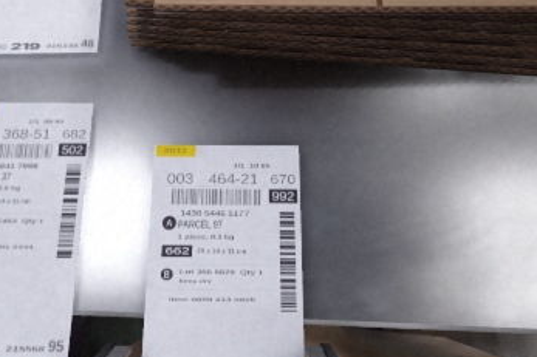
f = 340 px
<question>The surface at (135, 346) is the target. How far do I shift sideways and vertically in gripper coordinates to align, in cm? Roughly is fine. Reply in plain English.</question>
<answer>To center the surface at (135, 346) on the tool axis, the gripper moves 14cm to the left and 15cm down.</answer>
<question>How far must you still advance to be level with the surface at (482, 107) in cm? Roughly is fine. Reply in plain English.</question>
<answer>Something like 2cm.</answer>
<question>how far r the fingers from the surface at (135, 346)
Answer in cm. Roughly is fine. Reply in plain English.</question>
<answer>The surface at (135, 346) is 36cm away.</answer>
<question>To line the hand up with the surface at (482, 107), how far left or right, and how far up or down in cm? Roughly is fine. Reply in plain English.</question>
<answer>Move 15cm to the right and 13cm up to align with the surface at (482, 107).</answer>
